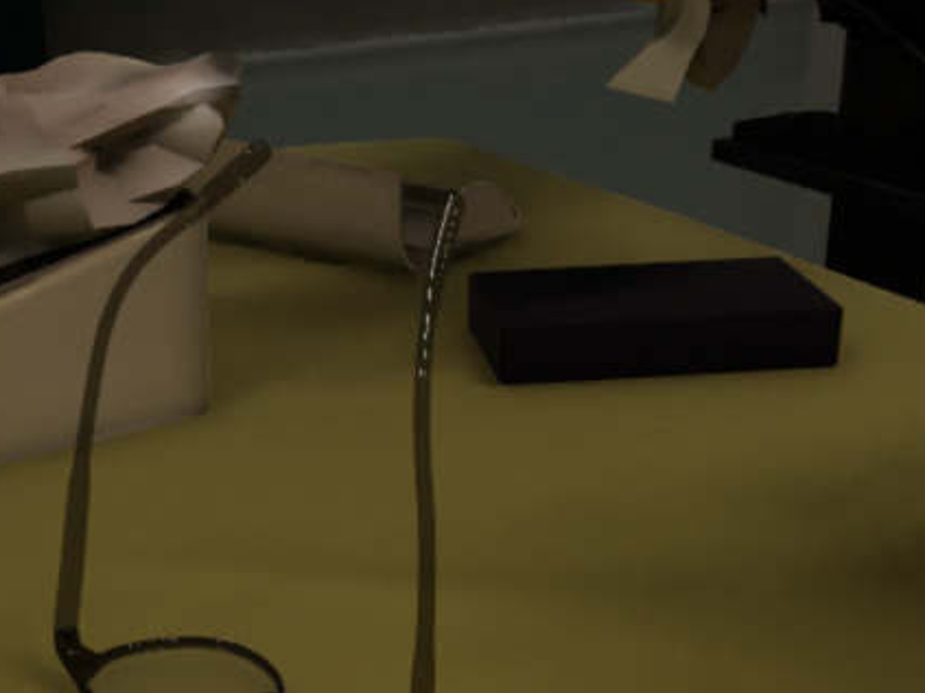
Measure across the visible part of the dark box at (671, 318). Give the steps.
Actual size ≈ 15.1 cm
Edges: (470, 329), (843, 310)
Size in pixels = √((843 - 470)² + (329 - 310)²) = 373 px
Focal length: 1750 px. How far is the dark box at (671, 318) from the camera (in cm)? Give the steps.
Distance from the camera = focal length · actual size / size in pixels = 1750 · 15.1 / 373 = 70.8 cm
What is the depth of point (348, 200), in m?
0.849
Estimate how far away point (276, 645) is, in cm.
51.5
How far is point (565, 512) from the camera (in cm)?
59.5
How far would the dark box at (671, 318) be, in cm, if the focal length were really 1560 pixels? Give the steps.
Distance from the camera = focal length · actual size / size in pixels = 1560 · 15.1 / 373 = 63.2 cm
